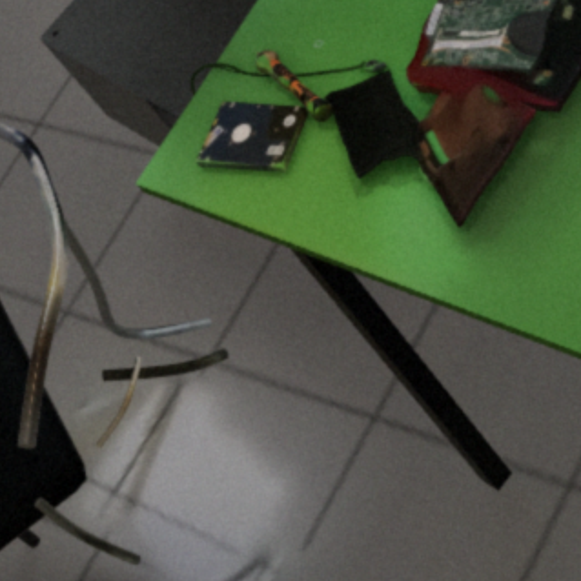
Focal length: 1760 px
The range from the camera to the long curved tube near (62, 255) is 6 ft.
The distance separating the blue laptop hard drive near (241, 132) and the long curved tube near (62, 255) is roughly 1 ft.
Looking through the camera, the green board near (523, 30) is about 5 ft away.
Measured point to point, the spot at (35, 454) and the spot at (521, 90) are 3 ft apart.
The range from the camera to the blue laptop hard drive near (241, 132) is 6 ft.
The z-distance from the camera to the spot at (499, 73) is 5 ft.
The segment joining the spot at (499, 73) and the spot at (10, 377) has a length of 3 ft.
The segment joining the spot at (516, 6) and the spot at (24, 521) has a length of 3 ft.
